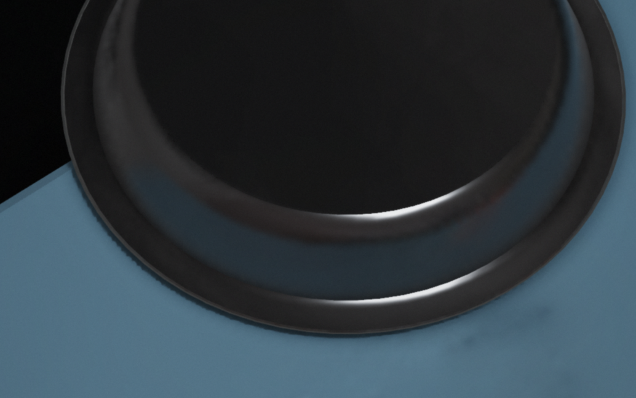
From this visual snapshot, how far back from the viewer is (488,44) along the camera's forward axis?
422 millimetres

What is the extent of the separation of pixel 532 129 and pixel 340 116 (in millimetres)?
39

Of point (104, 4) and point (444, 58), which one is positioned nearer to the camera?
point (444, 58)

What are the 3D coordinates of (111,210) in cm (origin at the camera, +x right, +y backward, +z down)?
(-4.3, -42.1, 0.2)

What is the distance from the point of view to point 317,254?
40.3cm

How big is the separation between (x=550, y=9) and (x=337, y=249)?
72mm

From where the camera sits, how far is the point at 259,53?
42.0 cm

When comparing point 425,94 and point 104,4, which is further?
point 104,4

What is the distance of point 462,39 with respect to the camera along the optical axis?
42.2 cm

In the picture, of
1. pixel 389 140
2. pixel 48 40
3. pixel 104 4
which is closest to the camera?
pixel 389 140

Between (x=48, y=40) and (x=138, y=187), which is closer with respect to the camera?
(x=138, y=187)

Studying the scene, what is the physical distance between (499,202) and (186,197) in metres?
0.063

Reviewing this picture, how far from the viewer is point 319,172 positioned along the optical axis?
1.329ft

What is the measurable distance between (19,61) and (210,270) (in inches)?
11.64

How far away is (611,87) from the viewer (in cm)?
43.8

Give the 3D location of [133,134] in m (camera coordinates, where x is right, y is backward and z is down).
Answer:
(-0.038, -0.415, -0.013)

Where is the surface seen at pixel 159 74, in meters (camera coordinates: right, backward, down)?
(-0.033, -0.417, -0.026)

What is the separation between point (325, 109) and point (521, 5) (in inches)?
1.94

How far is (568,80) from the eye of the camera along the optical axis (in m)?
0.420

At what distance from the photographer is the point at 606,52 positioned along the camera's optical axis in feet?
1.453

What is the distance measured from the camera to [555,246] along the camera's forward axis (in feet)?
1.371

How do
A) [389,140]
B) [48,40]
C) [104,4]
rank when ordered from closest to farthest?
1. [389,140]
2. [104,4]
3. [48,40]

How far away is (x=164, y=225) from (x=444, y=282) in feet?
0.192
